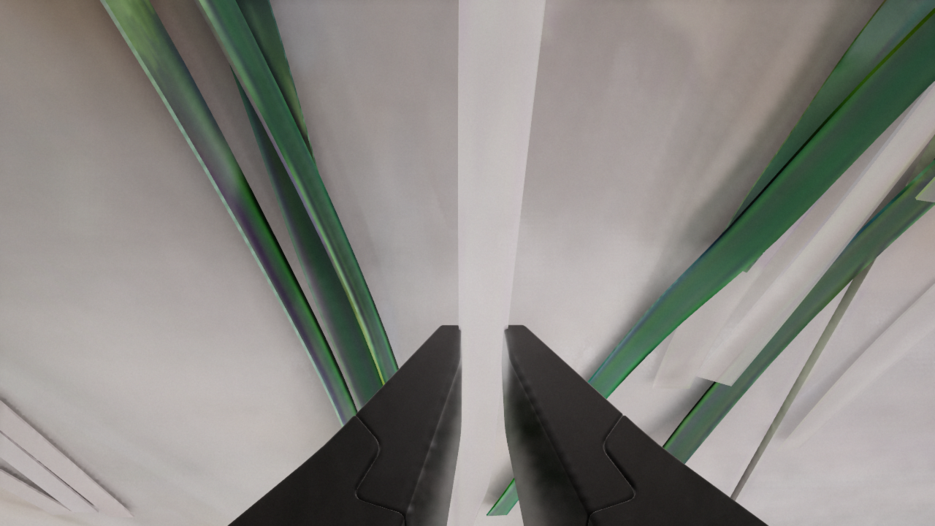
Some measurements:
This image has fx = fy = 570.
Q1. What is the forward (approach-axis) distance from the jaw tips to the white strip at (23, 493) in cm? A rough figure will do. Just the number.
A1. 4

Q2. Where does the white strip at (23, 493) sit, left or right, with respect to the gripper?
A2. left

